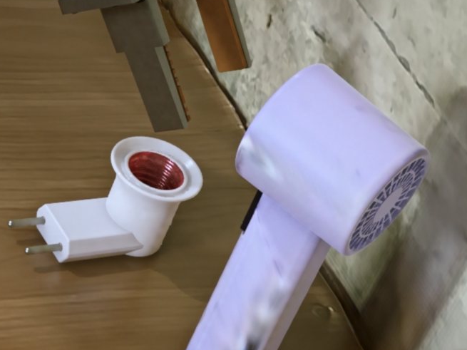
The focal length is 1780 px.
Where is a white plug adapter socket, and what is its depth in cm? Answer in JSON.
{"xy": [155, 199], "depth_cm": 82.0}
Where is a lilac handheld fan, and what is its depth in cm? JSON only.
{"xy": [309, 178], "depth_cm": 70.7}
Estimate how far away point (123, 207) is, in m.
0.83
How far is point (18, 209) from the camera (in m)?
0.85
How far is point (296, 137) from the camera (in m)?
0.71
